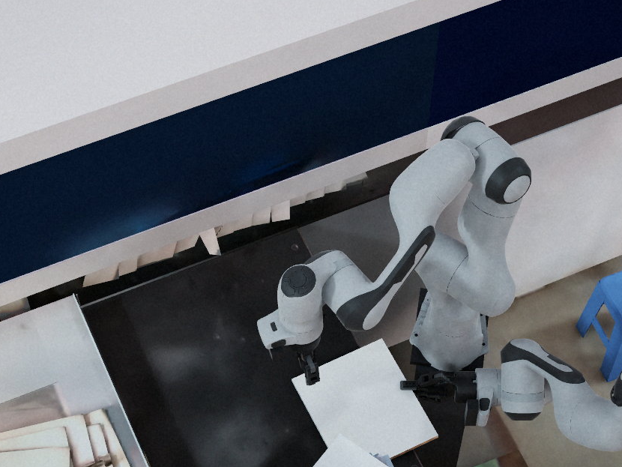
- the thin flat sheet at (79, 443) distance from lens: 340 cm
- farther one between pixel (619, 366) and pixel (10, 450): Pixel (619, 366)
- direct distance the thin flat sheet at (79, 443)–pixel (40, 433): 9 cm
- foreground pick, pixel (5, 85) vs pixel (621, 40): Pixel (5, 85)
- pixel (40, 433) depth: 340 cm
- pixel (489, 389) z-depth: 354 cm
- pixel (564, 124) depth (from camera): 405 cm
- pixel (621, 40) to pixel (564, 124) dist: 33 cm
